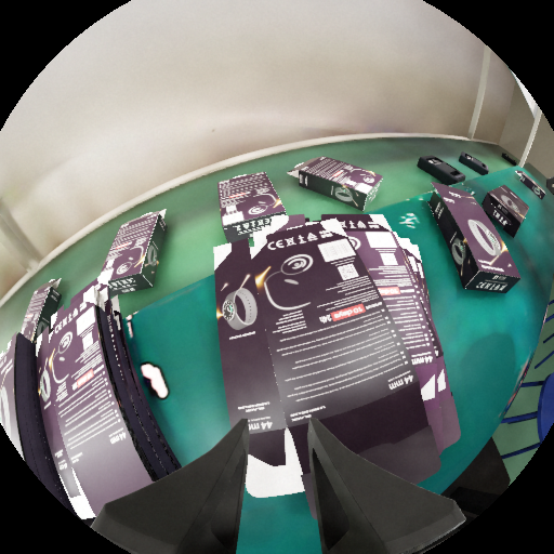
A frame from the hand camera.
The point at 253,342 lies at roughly 16 centimeters from the camera.
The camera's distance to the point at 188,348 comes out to 20 centimeters.
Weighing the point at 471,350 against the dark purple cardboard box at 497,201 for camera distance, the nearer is the point at 471,350.
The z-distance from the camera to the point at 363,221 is 23 centimeters.
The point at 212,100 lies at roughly 46 centimeters from the camera.
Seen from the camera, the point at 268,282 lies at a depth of 19 centimeters.
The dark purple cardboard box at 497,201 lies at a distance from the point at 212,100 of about 76 centimeters.
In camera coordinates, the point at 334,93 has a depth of 57 centimeters.
